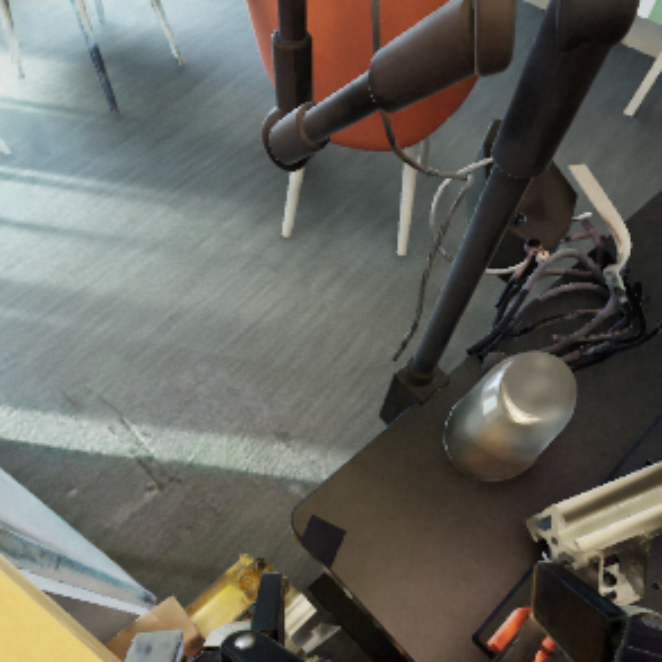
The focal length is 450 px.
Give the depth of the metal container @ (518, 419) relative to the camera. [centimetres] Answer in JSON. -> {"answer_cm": 28.5}
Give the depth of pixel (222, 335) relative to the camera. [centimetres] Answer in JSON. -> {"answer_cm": 135.0}
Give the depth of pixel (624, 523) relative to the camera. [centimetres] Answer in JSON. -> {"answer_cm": 25.2}
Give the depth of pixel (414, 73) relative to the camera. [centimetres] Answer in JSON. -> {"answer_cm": 22.7}
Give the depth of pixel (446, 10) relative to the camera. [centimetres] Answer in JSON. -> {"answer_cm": 21.0}
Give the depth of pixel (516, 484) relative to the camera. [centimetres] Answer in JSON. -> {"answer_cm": 31.6}
